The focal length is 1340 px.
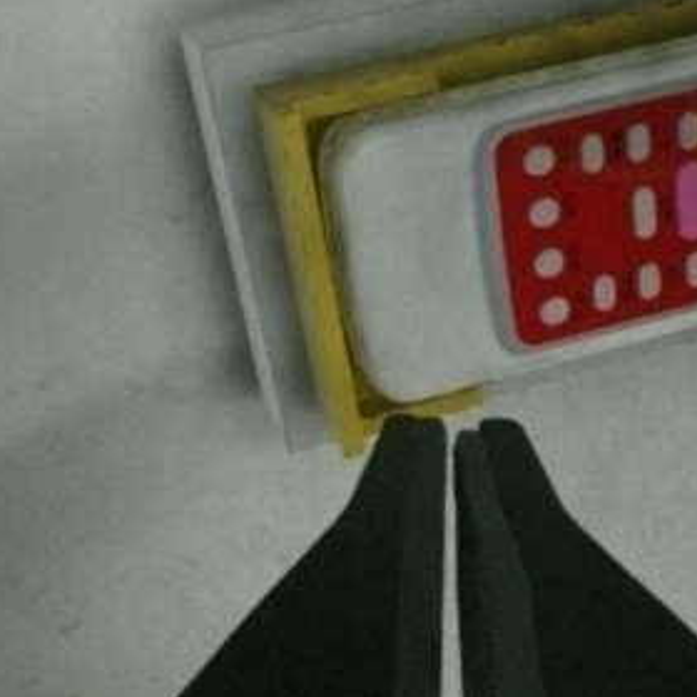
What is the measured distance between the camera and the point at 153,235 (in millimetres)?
281

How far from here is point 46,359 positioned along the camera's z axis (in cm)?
28.6

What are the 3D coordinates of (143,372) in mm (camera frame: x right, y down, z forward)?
(-44, 5, 292)

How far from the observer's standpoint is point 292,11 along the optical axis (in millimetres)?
256

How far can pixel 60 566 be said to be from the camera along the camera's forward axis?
0.30 meters

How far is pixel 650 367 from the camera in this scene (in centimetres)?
32.3

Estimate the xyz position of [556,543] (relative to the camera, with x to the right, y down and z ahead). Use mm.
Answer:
(23, 21, 146)

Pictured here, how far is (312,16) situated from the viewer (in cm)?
24.9

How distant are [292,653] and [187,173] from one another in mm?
167

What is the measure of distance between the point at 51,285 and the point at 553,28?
11.4 cm

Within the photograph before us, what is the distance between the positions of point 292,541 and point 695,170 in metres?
0.13

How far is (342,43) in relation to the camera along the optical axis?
0.802 ft

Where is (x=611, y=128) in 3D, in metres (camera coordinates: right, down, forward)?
(0.047, -0.039, 0.237)

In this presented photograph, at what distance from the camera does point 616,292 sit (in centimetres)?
25.0

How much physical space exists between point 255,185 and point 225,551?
101 mm

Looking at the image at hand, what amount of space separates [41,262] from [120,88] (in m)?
0.04

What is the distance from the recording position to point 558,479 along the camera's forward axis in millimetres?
329

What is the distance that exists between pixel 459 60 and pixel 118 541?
0.14 meters
